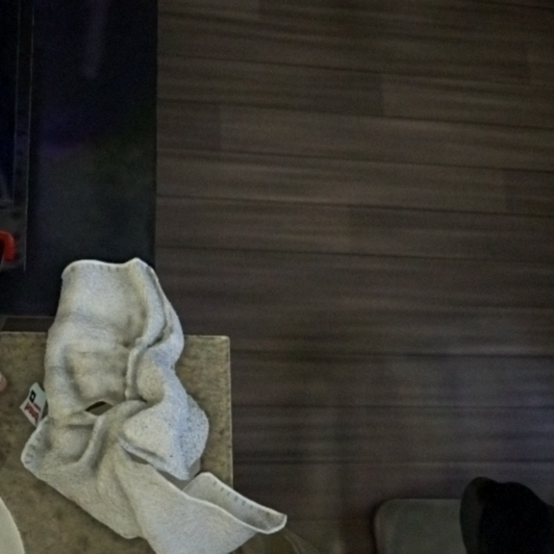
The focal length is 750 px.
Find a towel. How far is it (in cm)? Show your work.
Position in the image: (136, 483)
Edges: (32, 473), (185, 390)
Size in pixels = sqrt((185 - 32)^2 + (473 - 390)^2) = 174 px
Physical size ≈ 17.9 cm
Distance = focal length * physical size / size in pixels = 750 * 17.9 / 174 = 77.2 cm
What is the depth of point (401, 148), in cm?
195.2
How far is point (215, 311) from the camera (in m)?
1.766
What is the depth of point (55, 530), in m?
0.798
